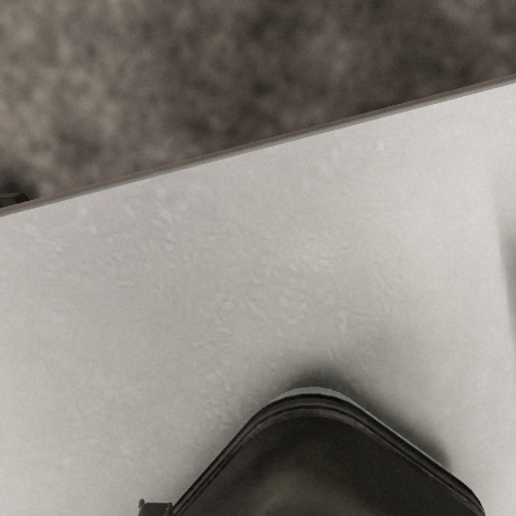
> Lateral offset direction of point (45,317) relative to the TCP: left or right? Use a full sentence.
In the photo, point (45,317) is found to the left of the gripper.
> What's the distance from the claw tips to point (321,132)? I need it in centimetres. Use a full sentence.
The Euclidean distance from the gripper fingertips to point (321,132) is 11.7 cm.
